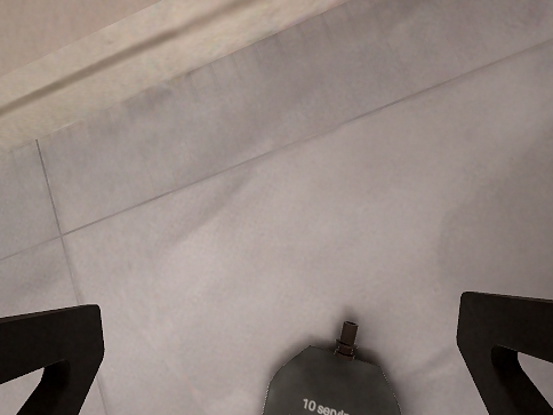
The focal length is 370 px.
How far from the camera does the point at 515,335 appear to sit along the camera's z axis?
2.76 inches

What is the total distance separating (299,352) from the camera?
10.66 inches

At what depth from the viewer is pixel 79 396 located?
0.271 ft

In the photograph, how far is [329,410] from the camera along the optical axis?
0.26m

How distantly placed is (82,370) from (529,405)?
0.304 ft

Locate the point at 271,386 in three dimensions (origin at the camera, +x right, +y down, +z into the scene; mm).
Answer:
(-4, 130, 271)

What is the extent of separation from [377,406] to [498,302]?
21.6cm

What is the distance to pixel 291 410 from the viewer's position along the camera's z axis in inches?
10.41

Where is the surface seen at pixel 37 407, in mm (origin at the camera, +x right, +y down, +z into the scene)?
(-47, 39, 74)

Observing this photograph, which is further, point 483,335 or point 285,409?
point 285,409

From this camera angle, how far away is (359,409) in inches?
10.01

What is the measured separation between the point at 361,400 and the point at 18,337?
0.24 meters

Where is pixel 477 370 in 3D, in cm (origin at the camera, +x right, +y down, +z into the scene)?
(4.5, 3.7, 8.4)

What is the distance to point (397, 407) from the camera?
25.5 centimetres

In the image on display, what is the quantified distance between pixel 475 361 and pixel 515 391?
0.44 inches

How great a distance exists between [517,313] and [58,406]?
3.60 inches

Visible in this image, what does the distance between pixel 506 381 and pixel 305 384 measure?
210mm

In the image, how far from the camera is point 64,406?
0.08 m

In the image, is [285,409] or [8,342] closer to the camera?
[8,342]

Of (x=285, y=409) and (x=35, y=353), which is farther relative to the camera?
(x=285, y=409)

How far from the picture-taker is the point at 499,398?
2.96 inches
